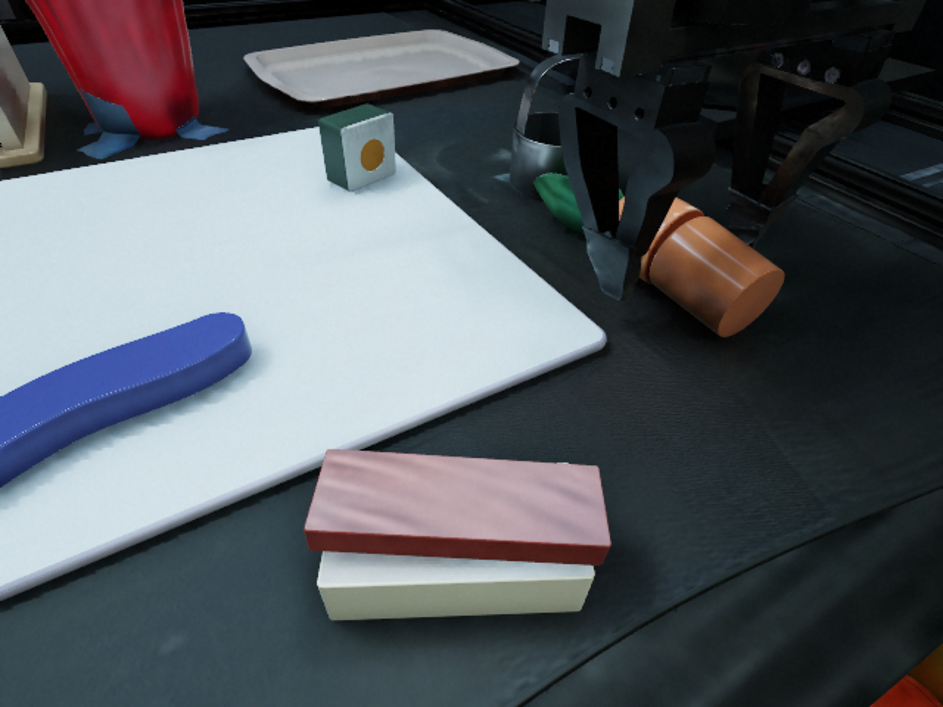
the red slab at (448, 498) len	2.9 in
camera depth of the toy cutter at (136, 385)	7.1 in
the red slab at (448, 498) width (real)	1.0 in
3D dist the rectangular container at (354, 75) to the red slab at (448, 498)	17.8 in
